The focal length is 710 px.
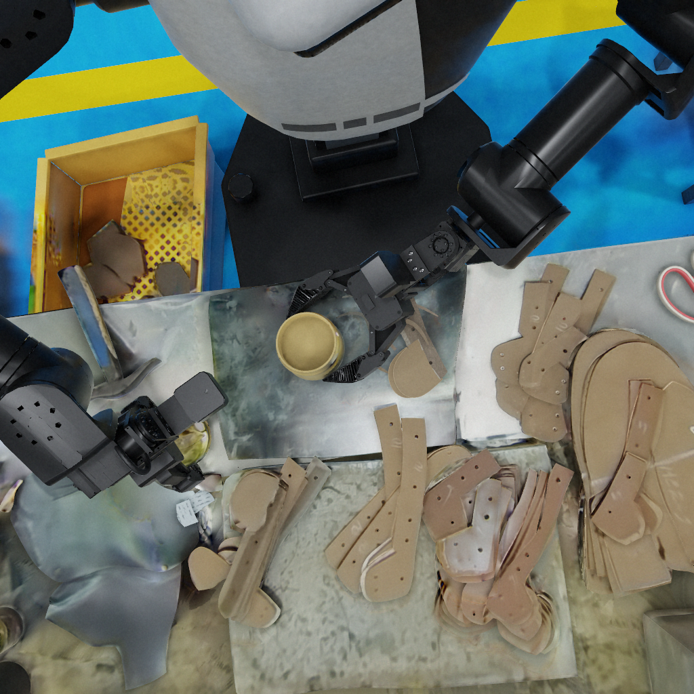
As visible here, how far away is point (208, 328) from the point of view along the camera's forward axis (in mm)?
1036

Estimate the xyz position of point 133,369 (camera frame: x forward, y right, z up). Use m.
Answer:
(1.038, -0.313, -0.032)

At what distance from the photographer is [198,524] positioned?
1018 mm

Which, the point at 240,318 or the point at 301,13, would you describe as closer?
the point at 301,13

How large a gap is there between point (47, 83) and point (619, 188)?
4.871 ft

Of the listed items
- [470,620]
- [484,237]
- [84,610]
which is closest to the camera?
[484,237]

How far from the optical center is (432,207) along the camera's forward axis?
1.48 meters

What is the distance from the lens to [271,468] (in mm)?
984

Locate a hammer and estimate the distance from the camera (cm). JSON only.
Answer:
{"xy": [107, 354], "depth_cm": 101.3}

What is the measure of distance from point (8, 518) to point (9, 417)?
469 millimetres

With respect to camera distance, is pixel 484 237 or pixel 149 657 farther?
pixel 149 657

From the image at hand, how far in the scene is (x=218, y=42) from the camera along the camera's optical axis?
19.78 inches

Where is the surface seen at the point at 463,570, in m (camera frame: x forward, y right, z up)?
(0.908, 0.149, -0.287)

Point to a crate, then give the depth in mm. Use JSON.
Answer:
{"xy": [96, 215], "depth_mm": 1663}

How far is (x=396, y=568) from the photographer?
953 millimetres

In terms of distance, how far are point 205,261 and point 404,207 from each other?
0.46 metres

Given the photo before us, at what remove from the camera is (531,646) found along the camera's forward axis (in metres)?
0.93

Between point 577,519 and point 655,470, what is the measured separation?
0.13 meters

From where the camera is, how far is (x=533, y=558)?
927 mm
